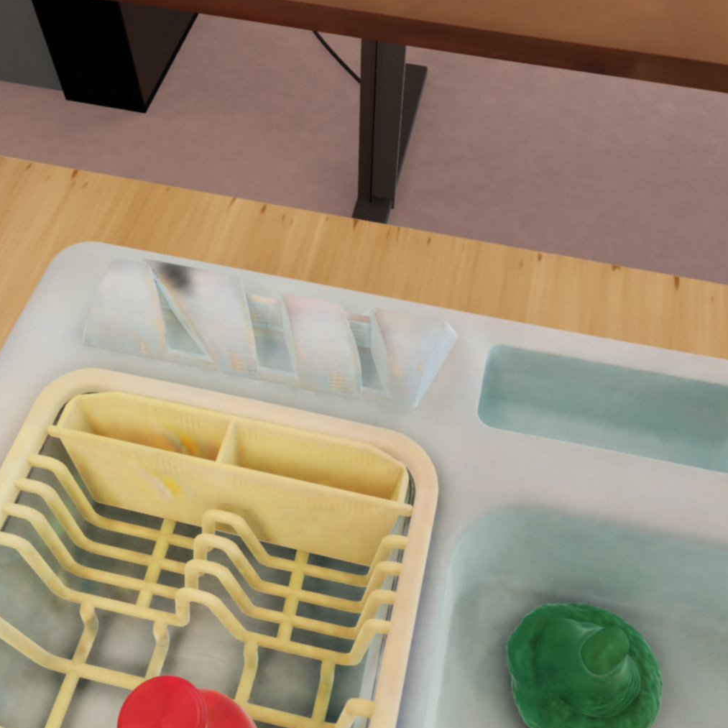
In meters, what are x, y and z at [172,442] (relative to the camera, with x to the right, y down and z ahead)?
(-0.064, 0.026, 0.278)

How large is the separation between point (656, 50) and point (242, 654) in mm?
319

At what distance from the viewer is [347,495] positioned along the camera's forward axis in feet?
0.819

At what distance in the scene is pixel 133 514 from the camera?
0.308 meters

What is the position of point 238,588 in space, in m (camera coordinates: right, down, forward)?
(-0.039, 0.070, 0.258)

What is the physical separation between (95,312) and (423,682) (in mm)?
156

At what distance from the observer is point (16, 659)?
27.0cm

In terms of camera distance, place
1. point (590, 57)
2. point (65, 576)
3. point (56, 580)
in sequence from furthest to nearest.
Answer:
1. point (590, 57)
2. point (65, 576)
3. point (56, 580)

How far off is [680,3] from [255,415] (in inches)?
11.97

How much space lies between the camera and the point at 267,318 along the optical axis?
28.5 centimetres

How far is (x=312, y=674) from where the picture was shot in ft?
0.914

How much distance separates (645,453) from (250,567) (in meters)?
0.152

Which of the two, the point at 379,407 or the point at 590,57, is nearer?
the point at 379,407

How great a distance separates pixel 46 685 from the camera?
0.901 feet

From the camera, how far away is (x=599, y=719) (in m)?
0.254

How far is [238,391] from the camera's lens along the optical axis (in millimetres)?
276

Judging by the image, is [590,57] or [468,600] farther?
[590,57]
